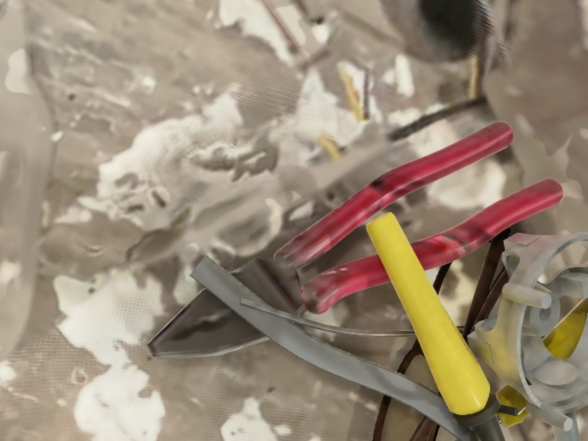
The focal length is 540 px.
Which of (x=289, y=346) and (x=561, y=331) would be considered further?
(x=561, y=331)

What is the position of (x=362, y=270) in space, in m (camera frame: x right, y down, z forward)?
(0.032, 0.024, 0.254)

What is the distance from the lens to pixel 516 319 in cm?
22.2

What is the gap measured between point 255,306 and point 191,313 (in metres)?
0.033

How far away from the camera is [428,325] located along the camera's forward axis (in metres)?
0.237

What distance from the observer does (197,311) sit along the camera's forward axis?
25.5 cm

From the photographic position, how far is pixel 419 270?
0.241m

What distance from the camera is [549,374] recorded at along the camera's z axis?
0.265 metres

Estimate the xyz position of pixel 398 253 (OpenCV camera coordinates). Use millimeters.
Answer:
(46, 15, 237)

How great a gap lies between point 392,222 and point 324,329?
0.059 m

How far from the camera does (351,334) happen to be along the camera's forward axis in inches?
10.01

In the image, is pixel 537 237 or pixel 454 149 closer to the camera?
pixel 537 237

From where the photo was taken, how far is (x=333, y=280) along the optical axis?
25.3 centimetres

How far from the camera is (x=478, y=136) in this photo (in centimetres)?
27.9

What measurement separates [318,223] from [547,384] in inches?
5.28

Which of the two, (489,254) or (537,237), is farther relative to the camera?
(489,254)

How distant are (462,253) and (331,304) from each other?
0.067 metres
